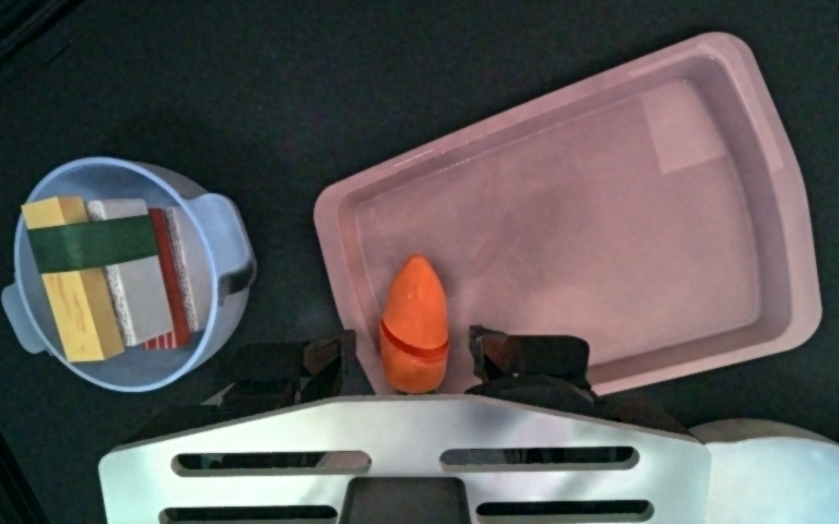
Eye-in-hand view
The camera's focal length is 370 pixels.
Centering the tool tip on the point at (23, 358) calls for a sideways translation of 29.2 cm left.
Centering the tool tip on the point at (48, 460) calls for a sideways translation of 28.2 cm left.
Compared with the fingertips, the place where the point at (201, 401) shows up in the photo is lower.
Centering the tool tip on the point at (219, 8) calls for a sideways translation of 11.1 cm left.
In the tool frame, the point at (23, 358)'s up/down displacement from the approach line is 3.9 cm down.
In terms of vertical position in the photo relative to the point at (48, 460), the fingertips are further up.
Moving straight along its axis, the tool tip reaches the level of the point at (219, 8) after 3.1 cm.
